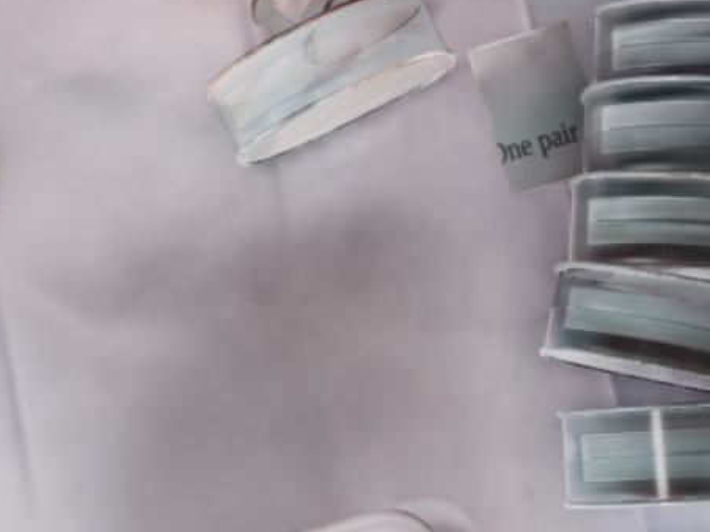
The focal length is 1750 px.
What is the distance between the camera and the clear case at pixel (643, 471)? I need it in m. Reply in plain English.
The camera's distance to the clear case at pixel (643, 471) comes out to 1.089 metres.
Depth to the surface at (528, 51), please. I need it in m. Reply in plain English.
Along the camera's viewing axis, the surface at (528, 51) is 1.228 metres out.
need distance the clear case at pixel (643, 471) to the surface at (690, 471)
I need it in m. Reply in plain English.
The estimated distance from the surface at (690, 471) to the clear case at pixel (643, 471) is 0.029 metres.
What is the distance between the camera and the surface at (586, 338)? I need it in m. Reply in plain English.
The range from the camera to the surface at (586, 338) is 1.110 metres.
